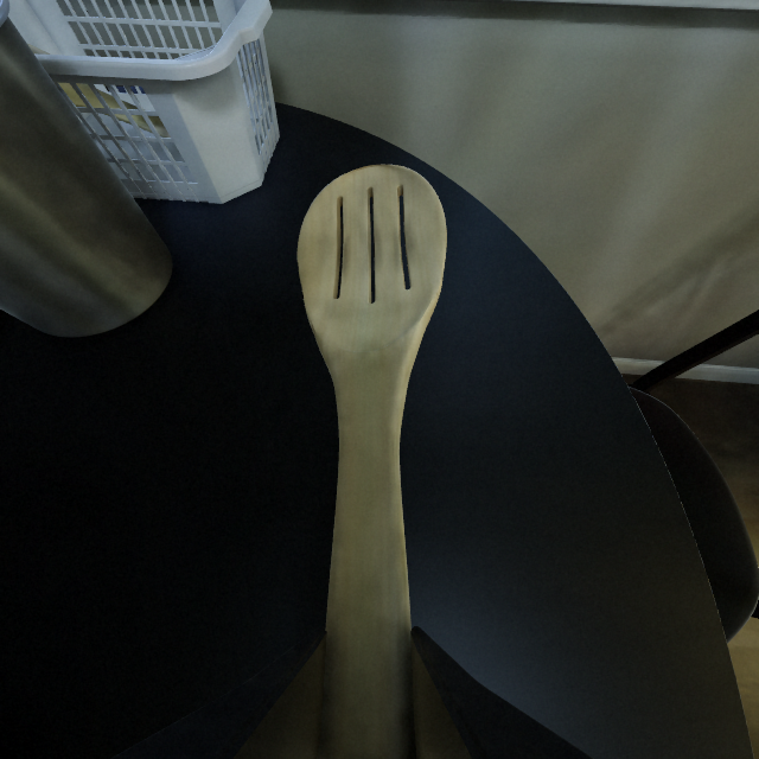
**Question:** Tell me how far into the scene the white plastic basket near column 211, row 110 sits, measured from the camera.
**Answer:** roughly 26.2 cm

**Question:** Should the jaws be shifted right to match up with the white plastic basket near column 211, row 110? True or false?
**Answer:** false

